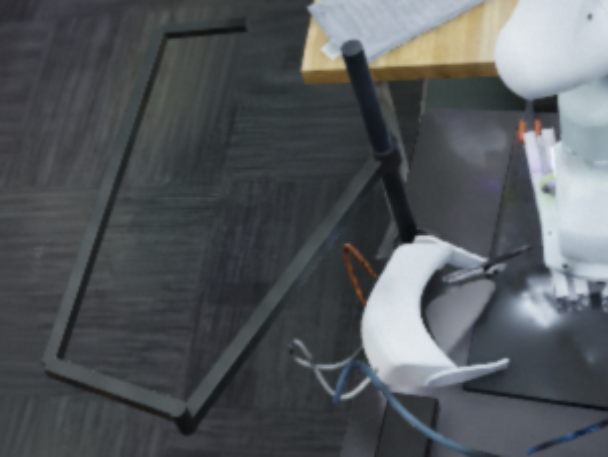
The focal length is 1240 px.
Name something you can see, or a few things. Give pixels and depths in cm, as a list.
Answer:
- white headset (397, 323): 173.4 cm

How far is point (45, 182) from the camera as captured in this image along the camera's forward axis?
321.1cm

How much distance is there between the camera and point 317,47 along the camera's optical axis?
7.352ft

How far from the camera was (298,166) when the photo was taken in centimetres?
305.7

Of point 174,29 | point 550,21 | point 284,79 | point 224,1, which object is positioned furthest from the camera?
point 224,1

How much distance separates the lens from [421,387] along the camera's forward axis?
5.820 feet

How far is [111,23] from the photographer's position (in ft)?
11.506

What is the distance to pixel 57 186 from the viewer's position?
319.3 cm

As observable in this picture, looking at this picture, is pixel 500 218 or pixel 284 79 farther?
pixel 284 79

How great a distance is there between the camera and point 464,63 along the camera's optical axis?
2.145 m

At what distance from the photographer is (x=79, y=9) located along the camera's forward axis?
11.723 feet

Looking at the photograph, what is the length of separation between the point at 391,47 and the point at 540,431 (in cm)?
78.2

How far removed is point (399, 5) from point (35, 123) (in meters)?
1.425

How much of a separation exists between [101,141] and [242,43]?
466mm

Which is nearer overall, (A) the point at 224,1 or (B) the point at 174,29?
(B) the point at 174,29

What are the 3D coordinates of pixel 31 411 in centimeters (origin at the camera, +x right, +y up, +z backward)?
(-62.4, -42.1, -281.2)

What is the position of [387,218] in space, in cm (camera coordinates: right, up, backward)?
(19.1, 2.4, -291.1)

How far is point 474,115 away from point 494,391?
1.636ft
